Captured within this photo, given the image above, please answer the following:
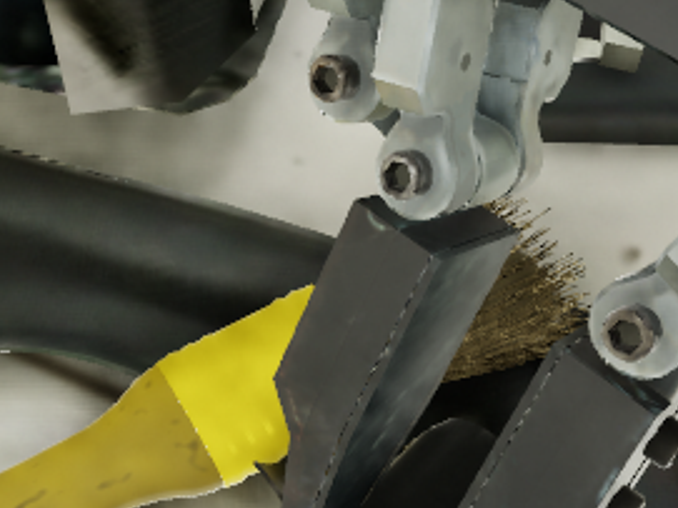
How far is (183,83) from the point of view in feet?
0.710

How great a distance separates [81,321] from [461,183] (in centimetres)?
12.5

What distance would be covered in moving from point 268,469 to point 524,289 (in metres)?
0.055

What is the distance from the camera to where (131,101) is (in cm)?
21.7

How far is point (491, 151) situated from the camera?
0.400 ft

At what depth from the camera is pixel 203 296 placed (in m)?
0.222

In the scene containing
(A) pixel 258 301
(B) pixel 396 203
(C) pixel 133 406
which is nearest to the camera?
(B) pixel 396 203

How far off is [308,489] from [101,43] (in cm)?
10.6

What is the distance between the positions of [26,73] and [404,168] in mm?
132

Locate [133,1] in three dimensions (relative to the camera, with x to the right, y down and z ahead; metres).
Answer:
(-0.037, -0.046, 0.202)

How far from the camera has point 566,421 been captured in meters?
0.113

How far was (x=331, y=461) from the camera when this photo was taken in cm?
13.3

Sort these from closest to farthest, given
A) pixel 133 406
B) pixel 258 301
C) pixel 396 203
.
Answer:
pixel 396 203 < pixel 133 406 < pixel 258 301

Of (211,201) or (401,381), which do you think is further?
(211,201)

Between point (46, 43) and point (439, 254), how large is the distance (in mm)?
131

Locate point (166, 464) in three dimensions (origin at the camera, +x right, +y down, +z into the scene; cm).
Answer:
(-2.9, 3.5, 18.6)

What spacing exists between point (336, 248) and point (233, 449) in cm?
7.2

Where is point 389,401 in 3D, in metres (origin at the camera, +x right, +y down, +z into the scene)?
(0.006, 0.018, 0.132)

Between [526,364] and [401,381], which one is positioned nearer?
[401,381]

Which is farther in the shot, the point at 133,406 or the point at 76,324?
the point at 76,324

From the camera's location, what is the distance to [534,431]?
0.378ft

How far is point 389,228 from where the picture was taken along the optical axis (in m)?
0.121

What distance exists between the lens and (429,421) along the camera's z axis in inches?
8.21
